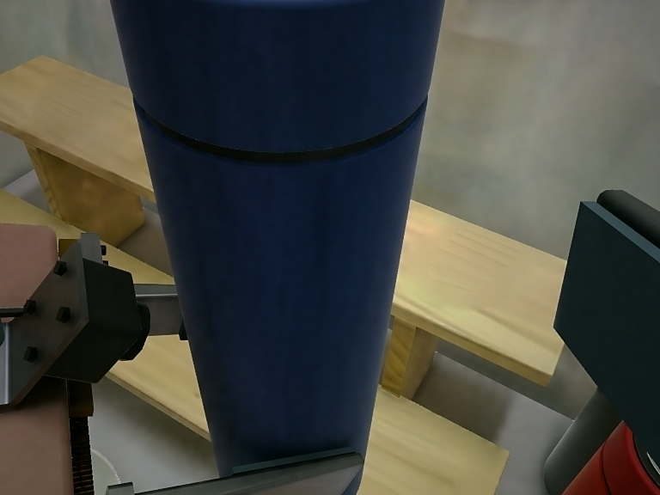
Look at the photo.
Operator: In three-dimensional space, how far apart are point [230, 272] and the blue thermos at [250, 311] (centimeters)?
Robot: 1.3
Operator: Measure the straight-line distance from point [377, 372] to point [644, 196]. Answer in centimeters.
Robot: 29.9
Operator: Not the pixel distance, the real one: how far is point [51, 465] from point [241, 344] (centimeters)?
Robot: 5.5
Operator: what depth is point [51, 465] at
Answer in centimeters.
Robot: 14.3
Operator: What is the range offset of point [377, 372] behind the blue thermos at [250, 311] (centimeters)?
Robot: 5.0
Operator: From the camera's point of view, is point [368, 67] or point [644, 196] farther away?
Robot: point [644, 196]
